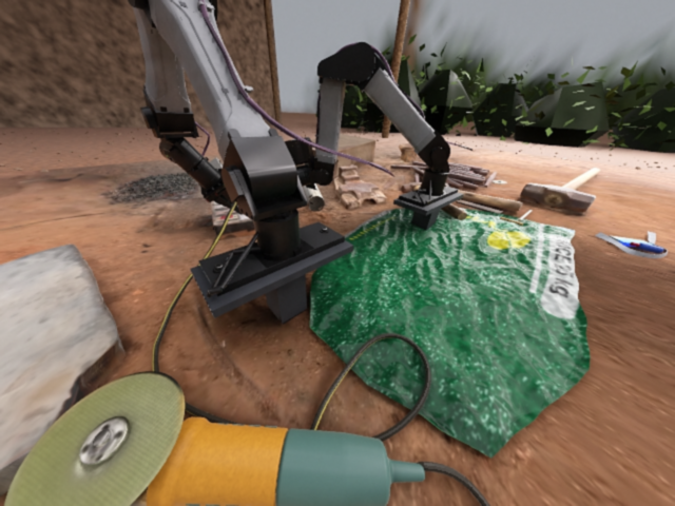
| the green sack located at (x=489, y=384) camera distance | 10.9 in |
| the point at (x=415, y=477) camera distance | 7.9 in |
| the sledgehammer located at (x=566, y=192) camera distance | 25.8 in |
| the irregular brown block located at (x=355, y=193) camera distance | 32.8 in |
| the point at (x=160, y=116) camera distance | 16.5 in |
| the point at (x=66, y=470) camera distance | 6.2 in |
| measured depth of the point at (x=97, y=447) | 6.5 in |
